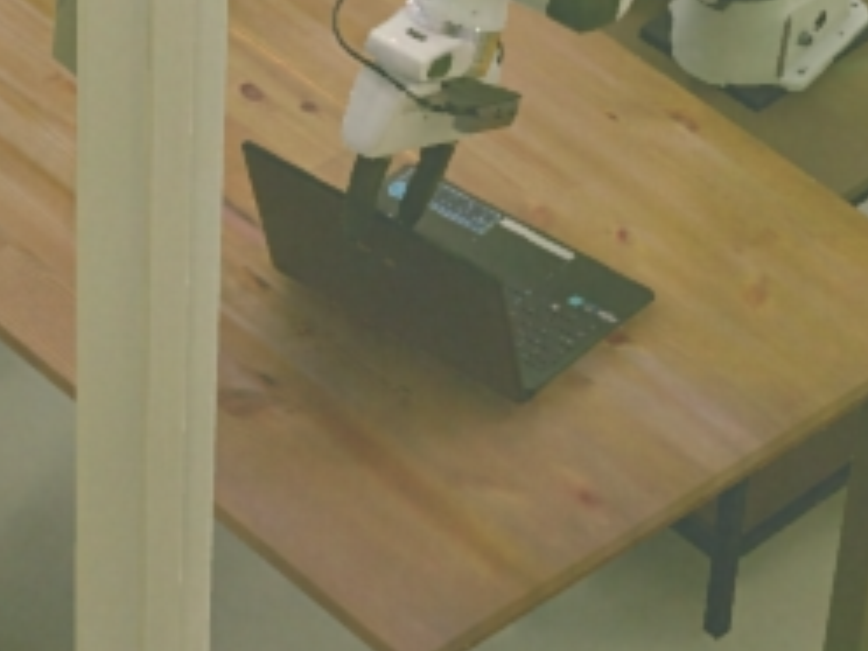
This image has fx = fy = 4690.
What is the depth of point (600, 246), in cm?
444.9
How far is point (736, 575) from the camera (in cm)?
505.1
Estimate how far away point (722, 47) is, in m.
4.861
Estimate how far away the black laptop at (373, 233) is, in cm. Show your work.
Actual size: about 36.5 cm
Edge pixels: (245, 164), (591, 351)
Apparent size = sqrt((591 - 245)^2 + (351 - 164)^2) = 393 px
Distance from the camera = focal length * actual size / apparent size = 4690 * 36.5 / 393 = 435.6 cm
